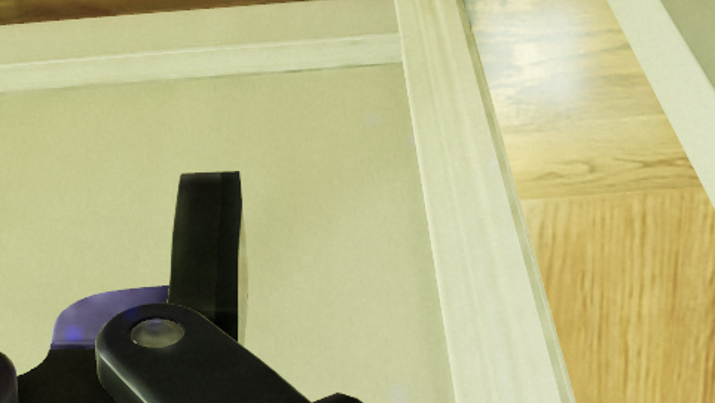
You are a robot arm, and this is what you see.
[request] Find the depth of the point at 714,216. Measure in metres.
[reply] Approximately 1.47 m
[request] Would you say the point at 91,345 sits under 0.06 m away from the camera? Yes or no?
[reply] No
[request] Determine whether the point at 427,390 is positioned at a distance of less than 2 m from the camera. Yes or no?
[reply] Yes
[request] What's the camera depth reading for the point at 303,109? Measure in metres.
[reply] Approximately 1.13 m
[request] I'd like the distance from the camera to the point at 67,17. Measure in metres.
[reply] Approximately 1.30 m
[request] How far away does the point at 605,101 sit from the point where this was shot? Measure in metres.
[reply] Approximately 1.38 m
